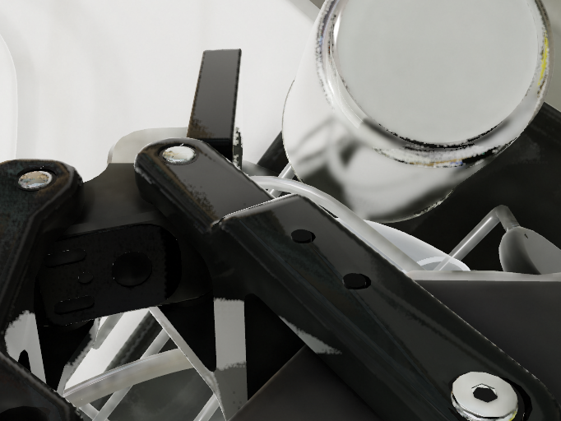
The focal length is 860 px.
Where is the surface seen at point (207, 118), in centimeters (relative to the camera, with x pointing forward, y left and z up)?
(13.1, 1.1, 1.4)

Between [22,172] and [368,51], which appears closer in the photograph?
[22,172]

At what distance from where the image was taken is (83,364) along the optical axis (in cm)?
45.2

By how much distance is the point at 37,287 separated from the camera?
11.4 cm

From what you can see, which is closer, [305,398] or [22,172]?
[305,398]

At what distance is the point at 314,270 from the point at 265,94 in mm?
270

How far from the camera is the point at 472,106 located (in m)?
0.20

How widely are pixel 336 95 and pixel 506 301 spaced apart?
0.353ft

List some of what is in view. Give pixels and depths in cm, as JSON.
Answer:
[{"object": "steel cup", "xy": [431, 61], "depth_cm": 19.8}]

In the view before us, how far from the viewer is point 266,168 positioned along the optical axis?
0.35 meters

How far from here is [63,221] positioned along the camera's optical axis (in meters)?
0.11

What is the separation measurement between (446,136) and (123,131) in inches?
8.59

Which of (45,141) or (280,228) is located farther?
(45,141)

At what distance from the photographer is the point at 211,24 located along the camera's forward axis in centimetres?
34.9

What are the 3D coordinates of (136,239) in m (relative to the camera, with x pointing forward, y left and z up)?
(0.114, 0.019, -0.004)

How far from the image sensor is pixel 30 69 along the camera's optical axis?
1.276 feet

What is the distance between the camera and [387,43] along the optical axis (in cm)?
19.8
